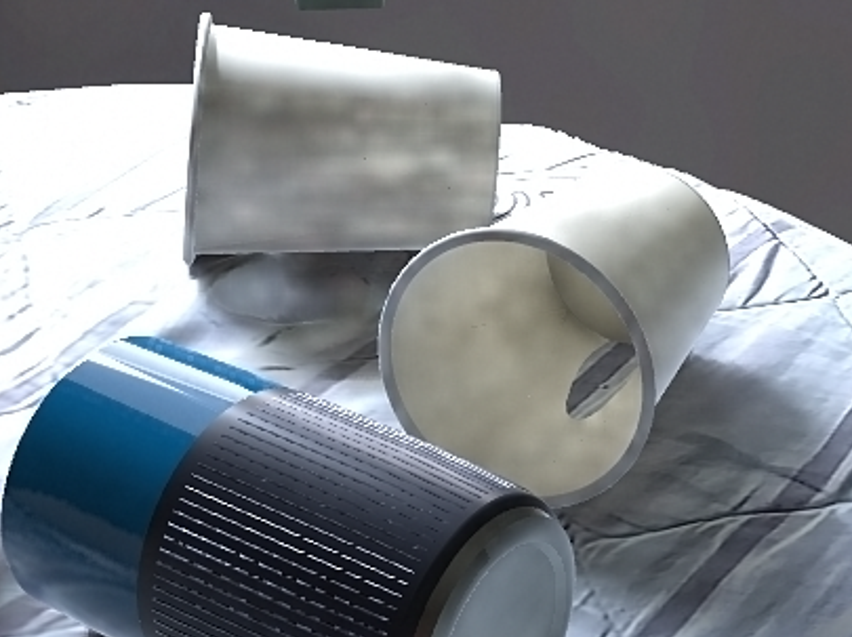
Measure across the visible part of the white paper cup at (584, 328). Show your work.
Actual size: about 6.7 cm
Edges: (431, 245), (672, 376)
Apparent size = sqrt((672 - 431)^2 + (376 - 245)^2) = 274 px
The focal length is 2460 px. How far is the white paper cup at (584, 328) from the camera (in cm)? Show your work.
Depth = focal length * actual size / apparent size = 2460 * 6.7 / 274 = 60.2 cm
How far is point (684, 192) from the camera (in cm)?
64.1
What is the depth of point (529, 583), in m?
0.501
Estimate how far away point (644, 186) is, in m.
0.633
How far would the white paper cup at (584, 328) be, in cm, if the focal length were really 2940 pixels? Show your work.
Depth = focal length * actual size / apparent size = 2940 * 6.7 / 274 = 71.9 cm
